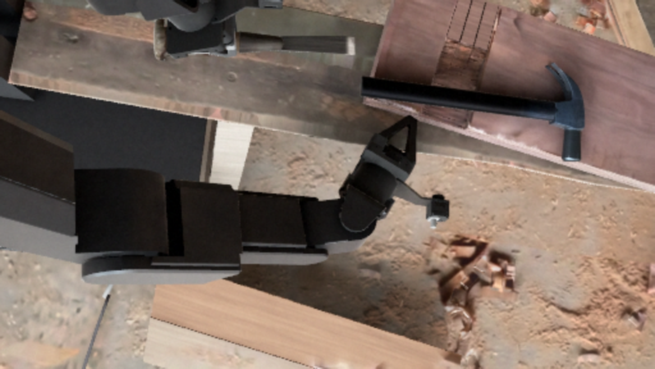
Which is the closer of the two, the point at (73, 113) or the point at (42, 144)?
Closer: the point at (42, 144)

Quick one: depth of the chisel @ (287, 41)?
Approximately 964 mm.

Give me the range from the camera to the point at (35, 17).
Maybe 1048 mm.

Where along the depth axis is the point at (78, 133), counting from the camera?
Roughly 1218 mm.

From the point at (78, 133), how far is the chisel @ (287, 41)?
Around 431 mm.

